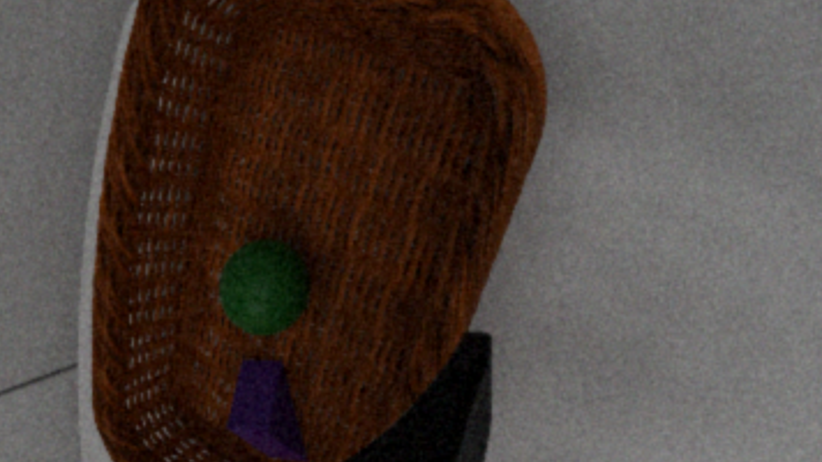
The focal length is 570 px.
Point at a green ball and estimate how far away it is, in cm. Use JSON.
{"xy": [257, 289], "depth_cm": 22.2}
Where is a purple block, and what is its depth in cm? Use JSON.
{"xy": [268, 398], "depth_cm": 26.4}
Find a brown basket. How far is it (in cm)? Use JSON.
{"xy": [419, 31], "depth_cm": 19.4}
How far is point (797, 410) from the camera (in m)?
0.21
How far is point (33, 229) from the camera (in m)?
0.29
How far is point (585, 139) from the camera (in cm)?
21.9
